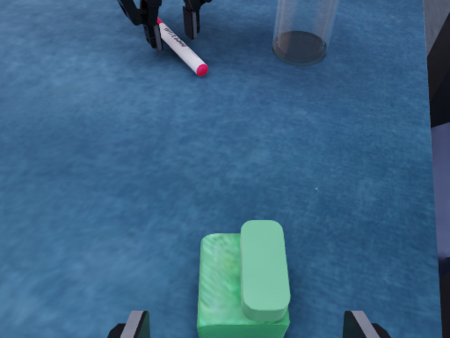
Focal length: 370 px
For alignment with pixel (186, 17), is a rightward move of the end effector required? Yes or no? No.
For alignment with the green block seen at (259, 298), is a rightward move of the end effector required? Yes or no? Yes.
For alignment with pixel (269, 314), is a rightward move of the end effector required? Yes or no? Yes.
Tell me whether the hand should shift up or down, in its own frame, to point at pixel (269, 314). Down.
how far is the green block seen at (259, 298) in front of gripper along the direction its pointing Approx. 4.9 centimeters.
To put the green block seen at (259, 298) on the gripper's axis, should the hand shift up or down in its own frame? Down.
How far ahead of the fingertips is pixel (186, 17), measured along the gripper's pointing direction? Approx. 34.4 centimeters.
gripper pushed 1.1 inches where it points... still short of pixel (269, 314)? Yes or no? Yes.
